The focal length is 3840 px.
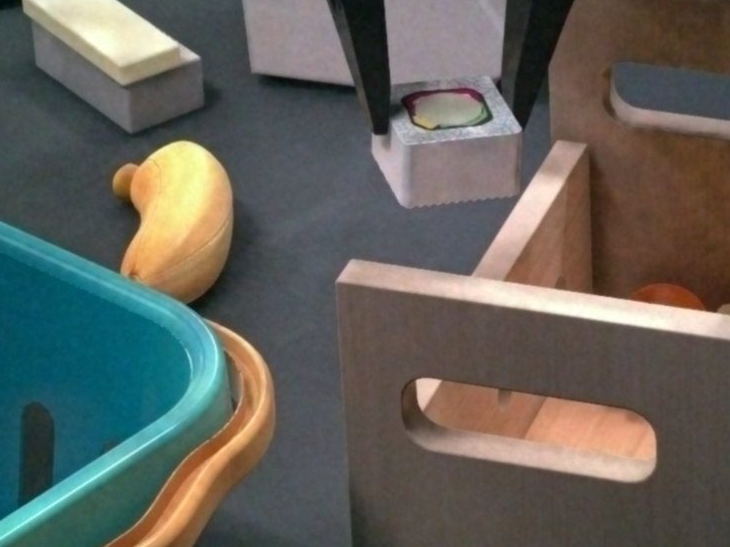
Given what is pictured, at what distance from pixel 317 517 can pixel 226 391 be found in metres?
0.161

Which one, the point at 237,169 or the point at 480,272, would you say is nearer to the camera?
the point at 480,272

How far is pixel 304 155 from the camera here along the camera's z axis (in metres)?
1.400

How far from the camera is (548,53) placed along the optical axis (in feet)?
3.667

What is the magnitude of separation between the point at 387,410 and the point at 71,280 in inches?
3.93

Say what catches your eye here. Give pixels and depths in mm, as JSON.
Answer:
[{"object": "toy omelette sushi", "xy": [90, 19], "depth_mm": 1430}, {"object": "white patterned block", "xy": [458, 128], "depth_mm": 1115}, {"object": "yellow banana", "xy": [192, 188], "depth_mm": 1322}, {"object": "blue basket", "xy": [17, 298], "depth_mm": 1116}]

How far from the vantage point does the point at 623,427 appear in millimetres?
1218

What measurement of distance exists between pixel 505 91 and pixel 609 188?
0.121 m

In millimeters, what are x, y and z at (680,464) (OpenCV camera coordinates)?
(86, 52, 1051)

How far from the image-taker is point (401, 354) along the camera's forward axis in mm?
1064

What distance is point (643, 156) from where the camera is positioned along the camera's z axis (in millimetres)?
1232

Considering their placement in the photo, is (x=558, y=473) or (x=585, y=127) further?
(x=585, y=127)

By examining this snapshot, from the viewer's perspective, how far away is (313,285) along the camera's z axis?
52.14 inches

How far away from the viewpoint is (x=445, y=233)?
1.350m

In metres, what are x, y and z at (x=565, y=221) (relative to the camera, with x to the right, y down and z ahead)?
(0.064, -0.017, 1.225)

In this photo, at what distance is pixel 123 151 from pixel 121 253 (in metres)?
0.071

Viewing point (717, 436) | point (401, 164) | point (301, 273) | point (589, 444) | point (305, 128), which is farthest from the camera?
point (305, 128)

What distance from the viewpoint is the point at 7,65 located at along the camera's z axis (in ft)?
4.820
